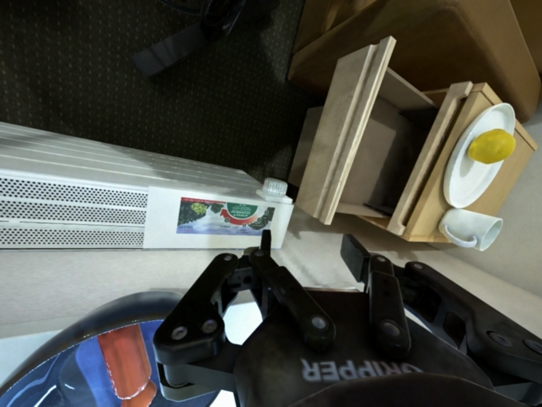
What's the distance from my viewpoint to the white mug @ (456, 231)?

50.1 centimetres.

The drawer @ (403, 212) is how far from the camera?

51.4 centimetres.

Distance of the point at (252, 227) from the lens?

43.1 centimetres.

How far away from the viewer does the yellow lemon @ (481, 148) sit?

42.8 centimetres.

